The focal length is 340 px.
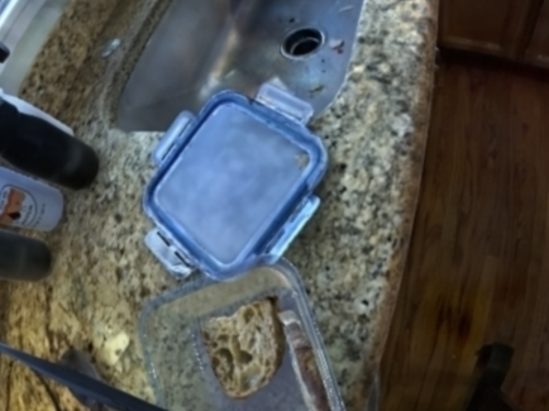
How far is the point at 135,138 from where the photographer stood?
0.445 metres

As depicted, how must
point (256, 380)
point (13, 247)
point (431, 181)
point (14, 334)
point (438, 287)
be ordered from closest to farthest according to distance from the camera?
point (256, 380), point (13, 247), point (14, 334), point (438, 287), point (431, 181)

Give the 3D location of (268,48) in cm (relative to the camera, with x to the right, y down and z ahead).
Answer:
(-1.6, -36.4, 73.8)

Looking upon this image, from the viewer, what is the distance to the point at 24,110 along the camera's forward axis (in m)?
0.408

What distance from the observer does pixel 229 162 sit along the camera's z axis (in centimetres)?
36.7

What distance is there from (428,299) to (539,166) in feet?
2.234

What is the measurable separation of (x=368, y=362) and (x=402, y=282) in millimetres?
926

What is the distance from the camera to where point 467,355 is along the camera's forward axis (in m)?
0.948

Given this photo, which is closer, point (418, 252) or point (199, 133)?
point (199, 133)

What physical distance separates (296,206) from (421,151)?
132 mm

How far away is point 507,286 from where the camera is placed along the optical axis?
37.88 inches

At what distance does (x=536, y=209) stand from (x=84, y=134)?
1.359 meters

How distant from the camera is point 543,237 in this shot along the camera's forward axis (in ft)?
3.132

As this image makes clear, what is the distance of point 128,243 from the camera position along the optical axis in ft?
1.303

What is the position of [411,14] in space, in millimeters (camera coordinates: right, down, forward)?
(160, -235, 348)

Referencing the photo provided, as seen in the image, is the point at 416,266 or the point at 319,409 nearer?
the point at 319,409

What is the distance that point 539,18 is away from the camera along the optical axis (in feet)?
2.612
